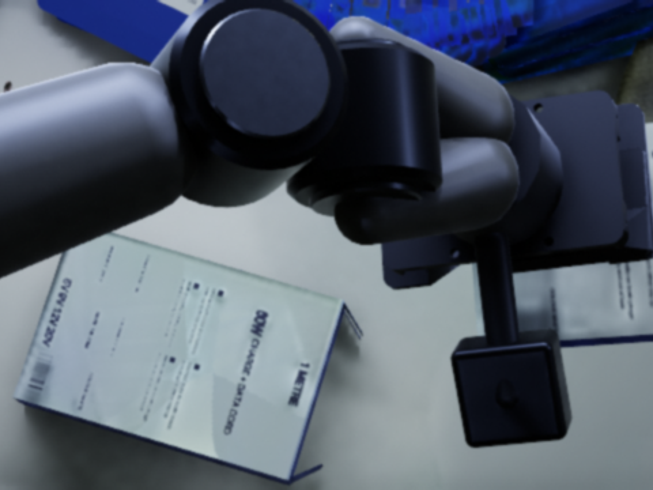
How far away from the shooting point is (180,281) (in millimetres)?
1035

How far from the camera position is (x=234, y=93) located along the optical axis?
0.650 meters

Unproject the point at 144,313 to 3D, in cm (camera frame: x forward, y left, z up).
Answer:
(103.2, 9.6, -3.6)

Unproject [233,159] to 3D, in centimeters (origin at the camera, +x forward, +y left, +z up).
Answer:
(65.1, 3.1, 2.8)

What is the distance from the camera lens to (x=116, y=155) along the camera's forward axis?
2.089 ft

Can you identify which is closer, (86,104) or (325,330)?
(86,104)

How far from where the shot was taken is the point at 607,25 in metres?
1.076

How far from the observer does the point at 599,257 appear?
81.2 cm

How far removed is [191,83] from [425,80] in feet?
0.338

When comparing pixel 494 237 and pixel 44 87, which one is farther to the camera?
pixel 494 237

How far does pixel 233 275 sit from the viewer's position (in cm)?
103.4

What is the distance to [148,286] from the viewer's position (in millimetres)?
1035

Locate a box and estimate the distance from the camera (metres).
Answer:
(257, 354), 1.024 metres

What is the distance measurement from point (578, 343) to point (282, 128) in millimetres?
289

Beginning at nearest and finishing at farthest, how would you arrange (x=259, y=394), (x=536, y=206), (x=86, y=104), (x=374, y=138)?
(x=86, y=104)
(x=374, y=138)
(x=536, y=206)
(x=259, y=394)

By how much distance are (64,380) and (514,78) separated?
0.301 m

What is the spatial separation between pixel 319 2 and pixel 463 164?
34.6 cm

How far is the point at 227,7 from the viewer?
0.661 metres
